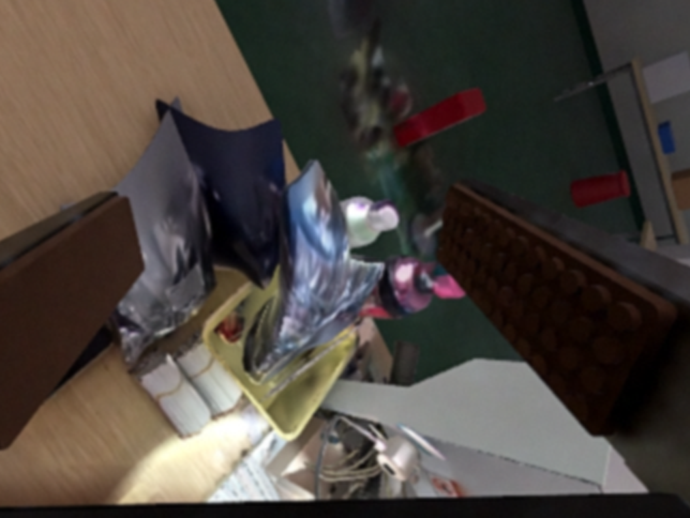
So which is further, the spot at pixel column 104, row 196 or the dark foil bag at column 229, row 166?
I think the dark foil bag at column 229, row 166.
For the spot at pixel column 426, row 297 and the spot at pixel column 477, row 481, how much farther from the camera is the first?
The gap is 6.9 inches.
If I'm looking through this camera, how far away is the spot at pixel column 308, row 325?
Roughly 16.6 inches.
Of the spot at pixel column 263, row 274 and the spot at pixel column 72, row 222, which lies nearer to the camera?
The spot at pixel column 72, row 222 is closest.
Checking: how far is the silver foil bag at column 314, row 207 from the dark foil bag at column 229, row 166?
Somewhere around 4.9 inches.
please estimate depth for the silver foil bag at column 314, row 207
17.6 inches or so.
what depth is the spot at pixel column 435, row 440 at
About 16.5 inches.
